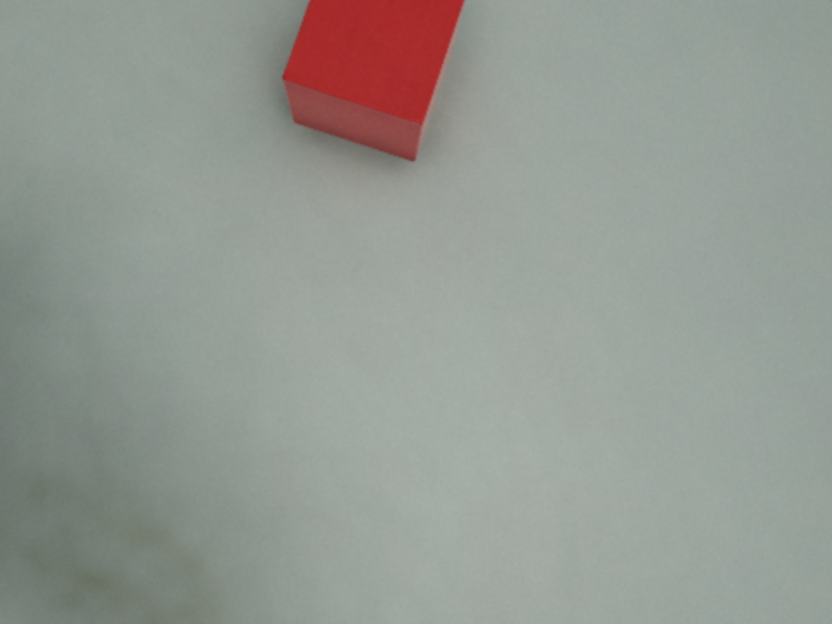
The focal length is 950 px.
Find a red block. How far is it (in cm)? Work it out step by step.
Position in the image: (347, 61)
Opposite edges: (300, 29), (443, 77)
Span in the image = √((443 − 300)² + (77 − 29)²) = 151 px
True span ≈ 4.0 cm
Depth = focal length × true span / span in the image = 950 × 4.0 / 151 = 25.2 cm
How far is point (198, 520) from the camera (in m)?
0.277
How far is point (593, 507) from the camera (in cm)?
27.8
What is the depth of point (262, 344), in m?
0.283
